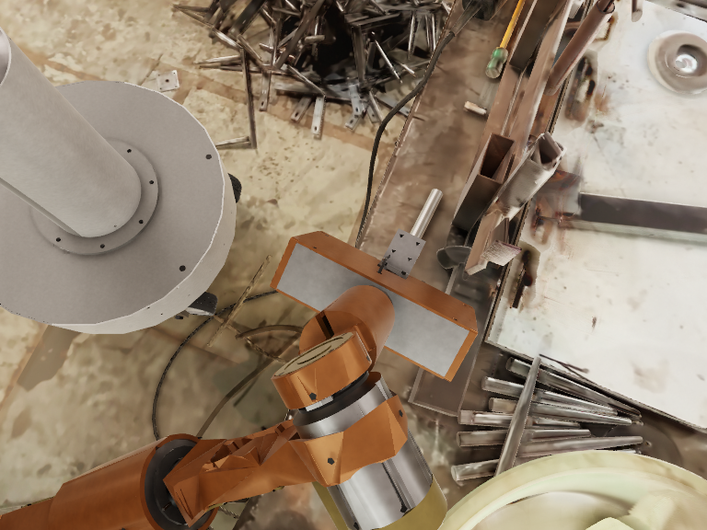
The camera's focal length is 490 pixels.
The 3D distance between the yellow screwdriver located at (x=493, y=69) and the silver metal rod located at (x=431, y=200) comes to 0.209 metres.
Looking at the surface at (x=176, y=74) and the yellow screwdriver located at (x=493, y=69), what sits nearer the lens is the yellow screwdriver located at (x=493, y=69).
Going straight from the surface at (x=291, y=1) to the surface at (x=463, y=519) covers 1.468 metres.
